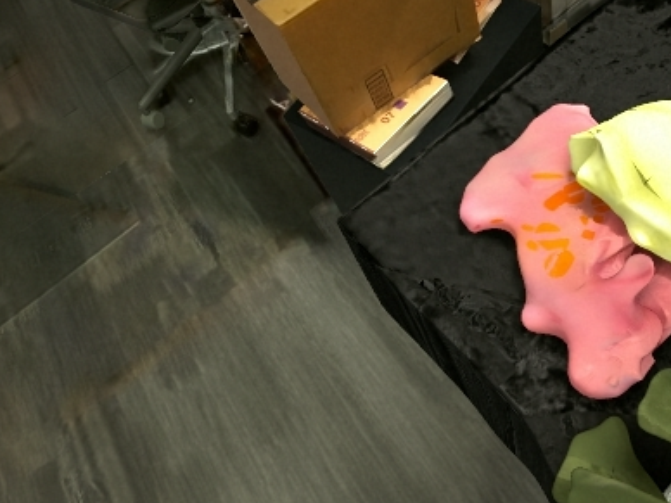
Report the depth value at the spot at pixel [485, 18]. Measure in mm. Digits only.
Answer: 1200
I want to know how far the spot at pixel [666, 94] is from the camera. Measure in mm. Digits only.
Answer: 555
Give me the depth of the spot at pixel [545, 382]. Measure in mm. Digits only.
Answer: 470
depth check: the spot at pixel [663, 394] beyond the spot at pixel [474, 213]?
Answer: No
